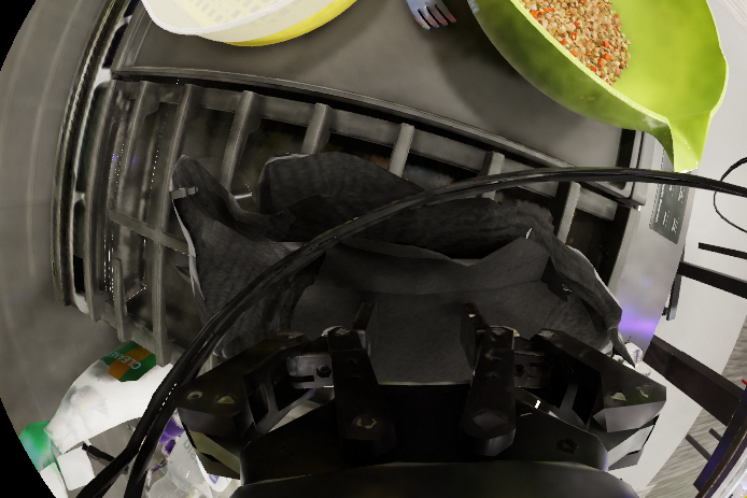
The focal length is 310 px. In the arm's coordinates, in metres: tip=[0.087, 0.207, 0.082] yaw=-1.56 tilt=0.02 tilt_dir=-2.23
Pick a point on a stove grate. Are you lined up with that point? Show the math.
Stove grate: pixel (357, 126)
Where the gripper would land: (418, 314)
Error right in the image ≈ -0.040 m
Error up in the image ≈ 0.111 m
Image right, in the arm's axes = (cos(yaw), sin(yaw)) = (cos(-1.56), sin(-1.56)) = (0.011, -1.000)
Image up, in the arm's axes = (-sin(yaw), cos(yaw)) = (1.000, 0.011)
Move = error right × image right + error up × image up = -0.040 × (0.011, -1.000) + 0.111 × (1.000, 0.011) = (0.111, 0.041) m
New position = tip + move = (0.087, 0.207) + (0.111, 0.041) = (0.198, 0.248) m
Length of the move = √(0.111² + 0.041²) = 0.118 m
Lined up (within 0.02 m)? 0.118 ≥ 0.02, so no
